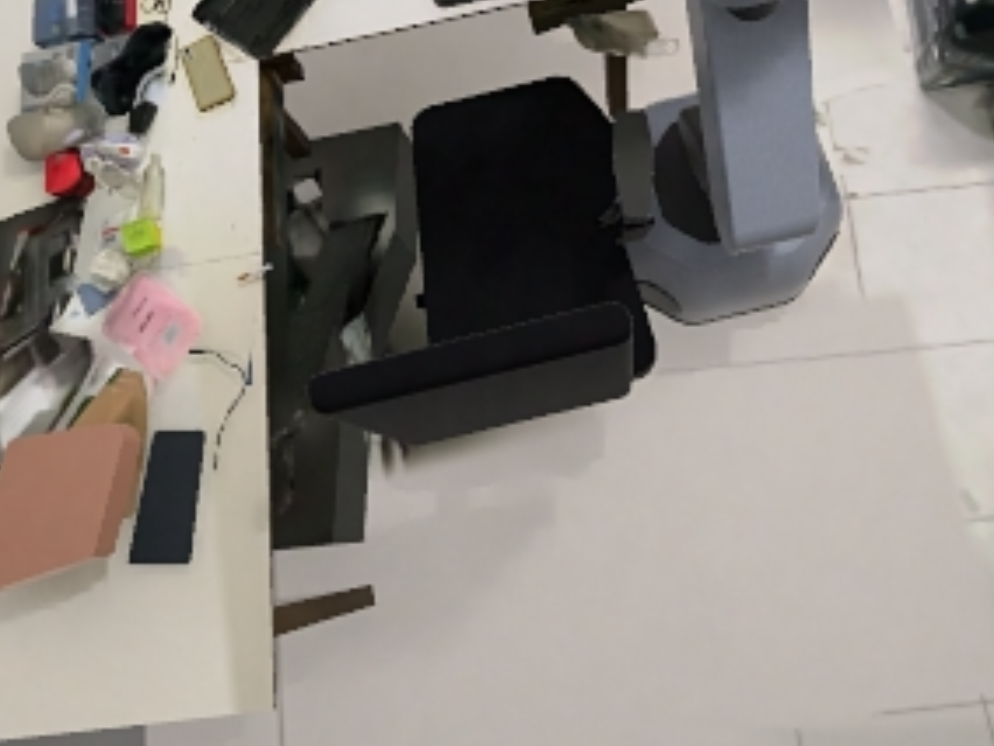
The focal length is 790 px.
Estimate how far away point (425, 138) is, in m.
1.721
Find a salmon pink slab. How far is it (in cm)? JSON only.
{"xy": [26, 523], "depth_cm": 123.7}
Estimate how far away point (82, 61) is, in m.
1.548
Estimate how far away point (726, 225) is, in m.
1.468
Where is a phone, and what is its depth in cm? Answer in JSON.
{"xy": [166, 509], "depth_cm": 131.5}
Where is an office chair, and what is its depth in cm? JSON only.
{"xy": [544, 173], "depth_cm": 166.2}
